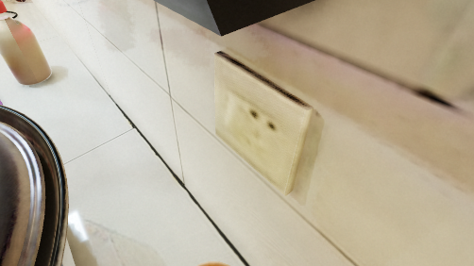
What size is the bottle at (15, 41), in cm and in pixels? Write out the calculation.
True span ≈ 17.9 cm
Opposite edges: (0, 17), (40, 81)
Span in the image = √((40 − 0)² + (81 − 17)²) = 75 px
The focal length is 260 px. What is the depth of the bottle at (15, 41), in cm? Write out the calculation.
Distance from the camera = focal length × true span ÷ span in the image = 260 × 17.9 ÷ 75 = 62.1 cm
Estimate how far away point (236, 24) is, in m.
0.10
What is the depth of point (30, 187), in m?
0.19
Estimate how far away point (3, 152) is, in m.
0.20
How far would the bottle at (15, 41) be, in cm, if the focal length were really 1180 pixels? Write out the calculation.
Distance from the camera = focal length × true span ÷ span in the image = 1180 × 17.9 ÷ 75 = 281.6 cm
